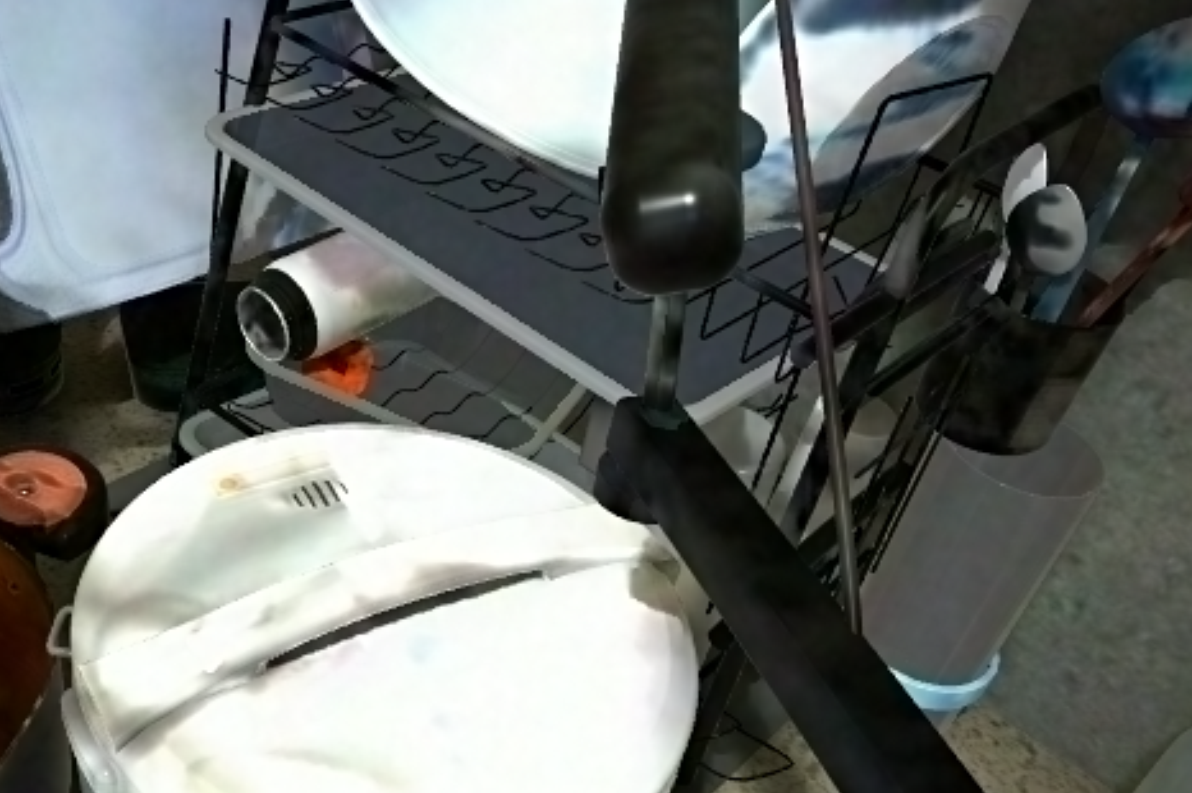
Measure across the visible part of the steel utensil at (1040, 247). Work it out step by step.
True size ≈ 3.6 cm
Opposite edges: (1010, 250), (1087, 244)
Apparent size = √((1087 - 1010)² + (250 - 244)²) = 77 px
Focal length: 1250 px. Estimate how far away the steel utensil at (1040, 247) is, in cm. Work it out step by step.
Distance = focal length × true size / apparent size = 1250 × 3.6 / 77 = 58.4 cm
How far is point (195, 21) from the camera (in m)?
0.856
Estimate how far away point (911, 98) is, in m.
0.600
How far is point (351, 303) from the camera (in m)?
0.864
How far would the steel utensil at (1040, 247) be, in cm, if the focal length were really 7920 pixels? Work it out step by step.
Distance = focal length × true size / apparent size = 7920 × 3.6 / 77 = 370.3 cm
